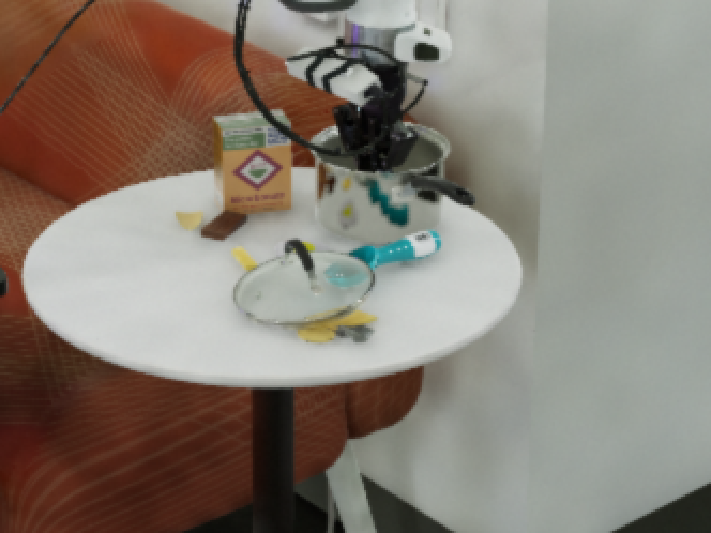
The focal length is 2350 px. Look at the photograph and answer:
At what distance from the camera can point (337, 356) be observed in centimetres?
264.3

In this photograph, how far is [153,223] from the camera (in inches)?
116.96

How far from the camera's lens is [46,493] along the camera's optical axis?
117.32 inches

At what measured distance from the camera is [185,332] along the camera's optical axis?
106.00 inches

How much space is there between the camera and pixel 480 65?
10.279 feet

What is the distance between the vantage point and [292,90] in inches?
127.49

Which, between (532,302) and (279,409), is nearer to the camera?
(279,409)

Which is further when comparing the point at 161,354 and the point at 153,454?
the point at 153,454

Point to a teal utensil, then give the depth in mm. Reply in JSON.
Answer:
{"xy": [399, 253], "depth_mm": 2840}

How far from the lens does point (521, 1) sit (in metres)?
3.035

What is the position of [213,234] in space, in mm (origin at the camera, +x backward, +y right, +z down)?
(-2925, -177, -40)

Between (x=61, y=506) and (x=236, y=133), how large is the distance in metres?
0.526

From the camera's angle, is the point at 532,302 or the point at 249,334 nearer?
the point at 249,334

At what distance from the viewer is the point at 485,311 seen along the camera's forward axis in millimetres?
2752

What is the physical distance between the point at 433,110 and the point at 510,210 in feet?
0.614

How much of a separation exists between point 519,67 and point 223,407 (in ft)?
1.955

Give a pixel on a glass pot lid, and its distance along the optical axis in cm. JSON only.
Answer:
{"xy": [270, 292], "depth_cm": 272.5}

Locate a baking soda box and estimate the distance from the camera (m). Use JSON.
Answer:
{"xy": [249, 168], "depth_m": 2.973}

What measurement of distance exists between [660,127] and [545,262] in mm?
257

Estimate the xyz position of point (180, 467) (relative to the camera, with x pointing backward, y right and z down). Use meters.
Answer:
(-3.081, -0.229, 0.265)
